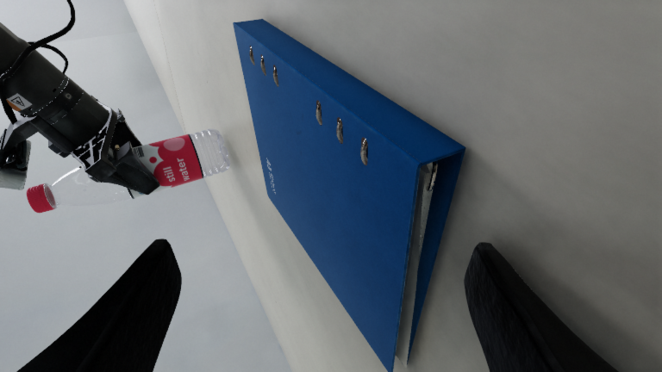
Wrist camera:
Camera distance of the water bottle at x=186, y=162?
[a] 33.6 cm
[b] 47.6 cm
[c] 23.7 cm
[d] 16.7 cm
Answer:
[b] 47.6 cm
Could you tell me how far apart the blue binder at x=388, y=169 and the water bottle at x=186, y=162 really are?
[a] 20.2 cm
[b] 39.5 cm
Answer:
[b] 39.5 cm
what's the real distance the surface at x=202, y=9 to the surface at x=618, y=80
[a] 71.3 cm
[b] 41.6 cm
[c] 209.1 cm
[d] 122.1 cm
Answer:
[b] 41.6 cm
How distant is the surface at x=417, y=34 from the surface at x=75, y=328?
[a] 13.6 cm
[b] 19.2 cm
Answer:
[a] 13.6 cm
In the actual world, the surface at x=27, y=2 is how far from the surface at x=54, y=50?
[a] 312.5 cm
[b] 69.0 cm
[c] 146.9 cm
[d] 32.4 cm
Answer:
[c] 146.9 cm
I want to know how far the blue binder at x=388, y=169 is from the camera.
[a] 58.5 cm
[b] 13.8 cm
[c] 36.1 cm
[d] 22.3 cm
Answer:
[b] 13.8 cm
